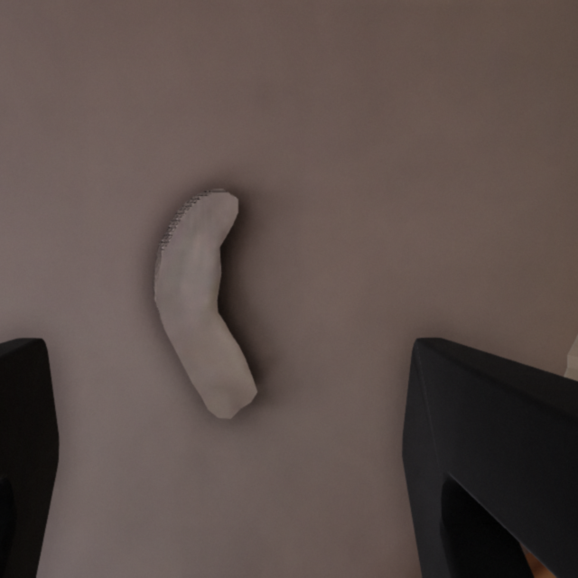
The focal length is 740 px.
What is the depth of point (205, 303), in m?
0.10
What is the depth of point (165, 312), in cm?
9.5
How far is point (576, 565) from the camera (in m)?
0.04
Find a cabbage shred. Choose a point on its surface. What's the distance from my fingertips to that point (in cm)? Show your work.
Where the fingertips would meet: at (230, 395), depth ≈ 7.6 cm
Cabbage shred: at (176, 262), depth ≈ 9.3 cm
Ahead = object depth − fingertip depth = 9.3 − 7.6 = 1.7 cm
Right of the fingertips ≈ -0.7 cm
Down from the fingertips ≈ -1.4 cm
Straight-line distance = √(ahead² + right² + down²) = √(1.7² + (-0.7)² + (-1.4)²) = 2.3 cm
